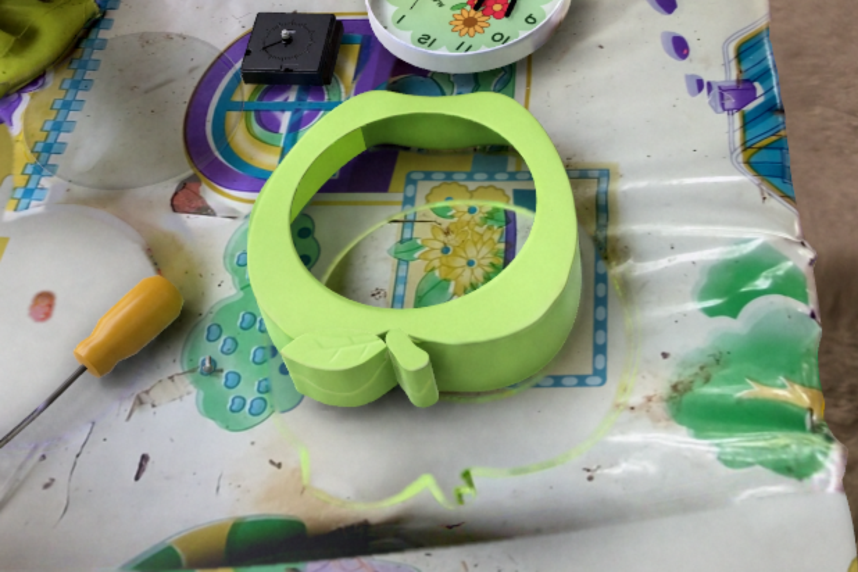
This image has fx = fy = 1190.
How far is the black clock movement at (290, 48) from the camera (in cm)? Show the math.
Actual size ~ 5.2 cm
Edges: (247, 47), (338, 50)
Size in the image = sqrt((338 - 247)**2 + (50 - 47)**2) = 91 px
Distance = focal length * actual size / size in the image = 1190 * 5.2 / 91 = 68.0 cm
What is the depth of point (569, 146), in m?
0.641
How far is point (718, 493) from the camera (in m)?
0.513
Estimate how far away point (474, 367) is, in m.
0.538
